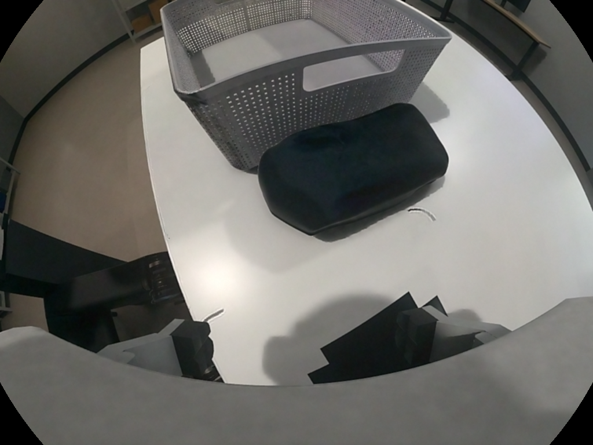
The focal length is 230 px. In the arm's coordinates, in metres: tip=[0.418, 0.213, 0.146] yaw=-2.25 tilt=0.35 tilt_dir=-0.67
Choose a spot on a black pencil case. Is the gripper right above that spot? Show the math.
Black pencil case: at (308, 186)
Where the gripper would land: (301, 313)
Error right in the picture ≈ 0.010 m
Error up in the picture ≈ 0.096 m
Picture right, in the arm's axes = (cos(yaw), sin(yaw)) = (cos(-2.25), sin(-2.25)) = (-0.628, -0.778)
Picture up, in the arm's axes = (-sin(yaw), cos(yaw)) = (0.778, -0.628)
Move = error right × picture right + error up × picture up = 0.010 × (-0.628, -0.778) + 0.096 × (0.778, -0.628) = (0.068, -0.068) m
New position = tip + move = (0.418, 0.213) + (0.068, -0.068) = (0.486, 0.145) m
Length of the move = √(0.068² + (-0.068)²) = 0.096 m
Lined up (within 0.02 m)? 0.096 ≥ 0.02, so no
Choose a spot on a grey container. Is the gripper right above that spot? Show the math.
Grey container: at (285, 62)
Where the gripper would land: (301, 313)
Error right in the picture ≈ -0.003 m
Error up in the picture ≈ 0.162 m
Picture right, in the arm's axes = (cos(yaw), sin(yaw)) = (cos(-2.25), sin(-2.25)) = (-0.628, -0.778)
Picture up, in the arm's axes = (-sin(yaw), cos(yaw)) = (0.778, -0.628)
Move = error right × picture right + error up × picture up = -0.003 × (-0.628, -0.778) + 0.162 × (0.778, -0.628) = (0.128, -0.099) m
New position = tip + move = (0.418, 0.213) + (0.128, -0.099) = (0.546, 0.114) m
Length of the move = √(0.128² + (-0.099)²) = 0.162 m
Lined up (within 0.02 m)? 0.162 ≥ 0.02, so no
